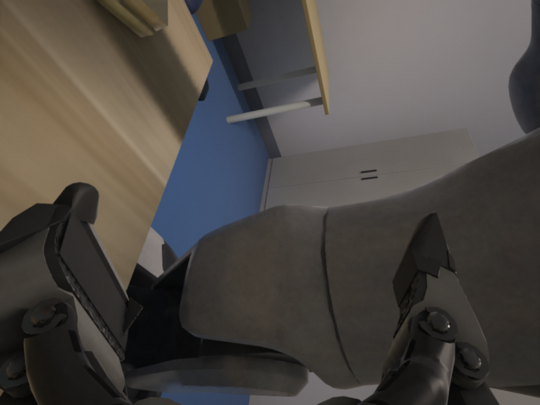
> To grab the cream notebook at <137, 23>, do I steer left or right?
Left
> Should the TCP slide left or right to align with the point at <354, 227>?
Right
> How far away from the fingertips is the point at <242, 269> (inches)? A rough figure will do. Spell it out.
Ten inches
